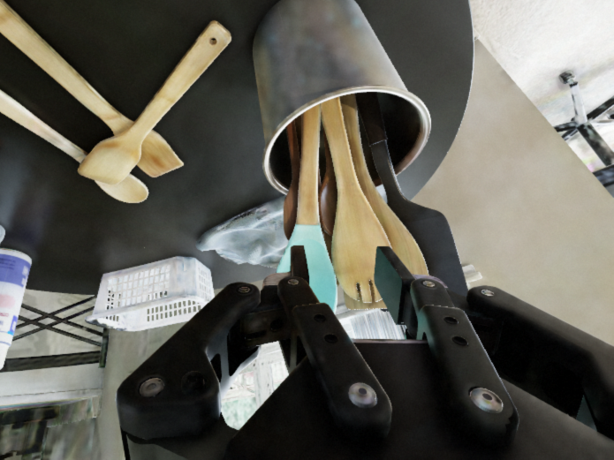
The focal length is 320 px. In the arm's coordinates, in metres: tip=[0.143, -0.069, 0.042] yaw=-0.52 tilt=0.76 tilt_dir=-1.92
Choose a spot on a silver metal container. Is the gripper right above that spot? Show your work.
Silver metal container: at (307, 52)
Going straight down, the gripper lands at: (299, 112)
Offset right in the picture: about 0.019 m
Offset up in the picture: about 0.005 m
Picture right, in the arm's axes = (cos(yaw), sin(yaw)) = (cos(-0.52), sin(-0.52)) = (0.868, -0.497)
Picture up, in the arm's axes = (-sin(yaw), cos(yaw)) = (0.497, 0.868)
Move = offset right * picture right + offset up * picture up = 0.019 * (0.868, -0.497) + 0.005 * (0.497, 0.868) = (0.019, -0.005) m
Goal = tip + move = (0.143, -0.069) + (0.019, -0.005) = (0.162, -0.074) m
Length of the move = sqrt(0.019^2 + (-0.005)^2) = 0.01965 m
Lined up (within 0.02 m)? 0.01965 < 0.02, so yes
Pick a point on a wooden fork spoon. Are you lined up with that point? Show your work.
Wooden fork spoon: at (355, 248)
Going straight down, the gripper lands at: (299, 112)
Offset right in the picture: about 0.049 m
Offset up in the picture: about -0.123 m
Picture right, in the arm's axes = (cos(yaw), sin(yaw)) = (cos(-0.52), sin(-0.52)) = (0.868, -0.497)
Picture up, in the arm's axes = (-sin(yaw), cos(yaw)) = (0.497, 0.868)
Move = offset right * picture right + offset up * picture up = 0.049 * (0.868, -0.497) + (-0.123) * (0.497, 0.868) = (-0.019, -0.131) m
Goal = tip + move = (0.143, -0.069) + (-0.019, -0.131) = (0.124, -0.200) m
Length of the move = sqrt((-0.019)^2 + (-0.131)^2) = 0.132 m
Lined up (within 0.02 m)? 0.132 >= 0.02, so no
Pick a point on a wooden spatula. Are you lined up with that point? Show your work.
Wooden spatula: at (16, 34)
Going straight down, the gripper lands at: (299, 112)
Offset right in the picture: about -0.238 m
Offset up in the picture: about -0.005 m (as if seen from straight overhead; perspective puts the point's pixel above the landing spot)
Picture right, in the arm's axes = (cos(yaw), sin(yaw)) = (cos(-0.52), sin(-0.52)) = (0.868, -0.497)
Picture up, in the arm's axes = (-sin(yaw), cos(yaw)) = (0.497, 0.868)
Move = offset right * picture right + offset up * picture up = -0.238 * (0.868, -0.497) + (-0.005) * (0.497, 0.868) = (-0.209, 0.114) m
Goal = tip + move = (0.143, -0.069) + (-0.209, 0.114) = (-0.066, 0.045) m
Length of the move = sqrt((-0.209)^2 + 0.114^2) = 0.238 m
Lined up (within 0.02 m)? 0.238 >= 0.02, so no
